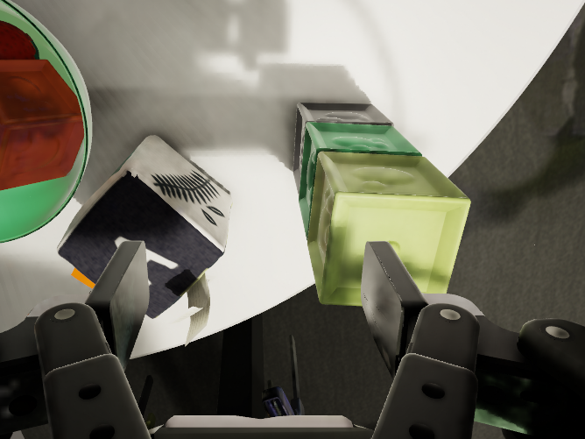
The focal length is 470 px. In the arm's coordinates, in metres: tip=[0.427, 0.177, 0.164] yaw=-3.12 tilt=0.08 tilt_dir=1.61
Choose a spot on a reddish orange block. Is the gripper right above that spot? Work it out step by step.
Reddish orange block: pixel (5, 106)
Where the gripper would land: (253, 111)
Gap right in the picture ≈ -0.135 m
Gap up in the picture ≈ 0.022 m
Picture right, in the arm's axes = (cos(yaw), sin(yaw)) = (cos(-3.12), sin(-3.12)) = (-1.000, -0.022)
Picture up, in the arm's axes = (-sin(yaw), cos(yaw)) = (0.022, -1.000)
Move = gap right × picture right + gap up × picture up = -0.135 × (-1.000, -0.022) + 0.022 × (0.022, -1.000) = (0.135, -0.019) m
Goal = tip + move = (0.427, 0.177) + (0.135, -0.019) = (0.562, 0.158) m
Distance to move = √(0.135² + (-0.019)²) = 0.136 m
Lined up (within 0.02 m)? 0.136 ≥ 0.02, so no
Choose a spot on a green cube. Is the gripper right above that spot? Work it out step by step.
Green cube: pixel (371, 140)
Where the gripper would land: (253, 111)
Gap right in the picture ≈ 0.065 m
Gap up in the picture ≈ 0.003 m
Picture right, in the arm's axes = (cos(yaw), sin(yaw)) = (cos(-3.12), sin(-3.12)) = (-1.000, -0.022)
Picture up, in the arm's axes = (-sin(yaw), cos(yaw)) = (0.022, -1.000)
Move = gap right × picture right + gap up × picture up = 0.065 × (-1.000, -0.022) + 0.003 × (0.022, -1.000) = (-0.065, -0.004) m
Goal = tip + move = (0.427, 0.177) + (-0.065, -0.004) = (0.362, 0.173) m
Distance to move = √((-0.065)² + (-0.004)²) = 0.065 m
Lined up (within 0.02 m)? 0.065 ≥ 0.02, so no
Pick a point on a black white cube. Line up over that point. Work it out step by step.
Black white cube: pixel (123, 207)
Where the gripper would land: (253, 111)
Gap right in the picture ≈ -0.077 m
Gap up in the picture ≈ -0.038 m
Picture right, in the arm's axes = (cos(yaw), sin(yaw)) = (cos(-3.12), sin(-3.12)) = (-1.000, -0.022)
Picture up, in the arm's axes = (-sin(yaw), cos(yaw)) = (0.022, -1.000)
Move = gap right × picture right + gap up × picture up = -0.077 × (-1.000, -0.022) + (-0.038) × (0.022, -1.000) = (0.076, 0.040) m
Goal = tip + move = (0.427, 0.177) + (0.076, 0.040) = (0.503, 0.217) m
Distance to move = √(0.076² + 0.040²) = 0.086 m
Lined up before the move (within 0.02 m)? 0.086 ≥ 0.02, so no
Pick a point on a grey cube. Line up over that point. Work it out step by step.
Grey cube: pixel (366, 116)
Where the gripper would land: (253, 111)
Gap right in the picture ≈ 0.075 m
Gap up in the picture ≈ 0.002 m
Picture right, in the arm's axes = (cos(yaw), sin(yaw)) = (cos(-3.12), sin(-3.12)) = (-1.000, -0.022)
Picture up, in the arm's axes = (-sin(yaw), cos(yaw)) = (0.022, -1.000)
Move = gap right × picture right + gap up × picture up = 0.075 × (-1.000, -0.022) + 0.002 × (0.022, -1.000) = (-0.075, -0.004) m
Goal = tip + move = (0.427, 0.177) + (-0.075, -0.004) = (0.352, 0.173) m
Distance to move = √((-0.075)² + (-0.004)²) = 0.075 m
Lined up before the move (within 0.02 m)? 0.075 ≥ 0.02, so no
